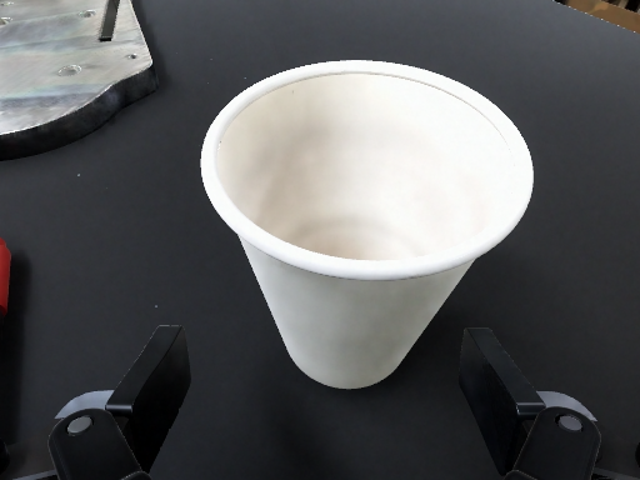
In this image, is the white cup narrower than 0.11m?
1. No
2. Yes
2
